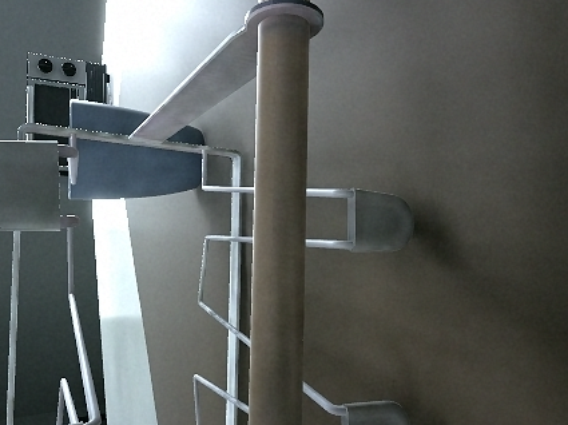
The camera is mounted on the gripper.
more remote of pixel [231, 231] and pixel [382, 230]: pixel [231, 231]
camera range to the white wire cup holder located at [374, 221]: 14 cm
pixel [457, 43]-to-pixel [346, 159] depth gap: 5 cm
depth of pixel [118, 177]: 31 cm
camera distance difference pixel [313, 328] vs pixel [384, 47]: 4 cm
